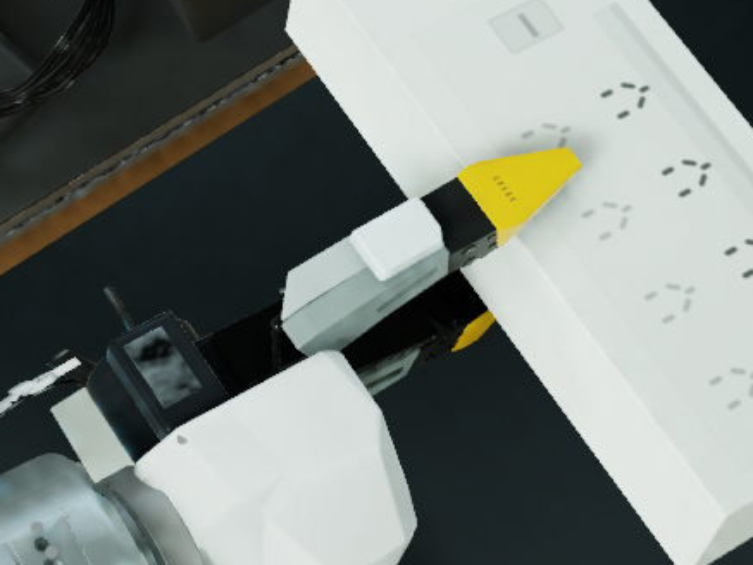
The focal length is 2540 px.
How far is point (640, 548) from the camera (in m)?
1.348
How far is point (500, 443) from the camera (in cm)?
138.0
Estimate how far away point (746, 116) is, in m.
1.446
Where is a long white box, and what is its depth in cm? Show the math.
Pixel: (738, 384)
Endpoints: (474, 289), (731, 101)
Apparent size = sqrt((731 - 474)^2 + (289 - 101)^2) = 318 px
Physical size: about 12.4 cm
Depth = focal length * physical size / apparent size = 2540 * 12.4 / 318 = 99.0 cm
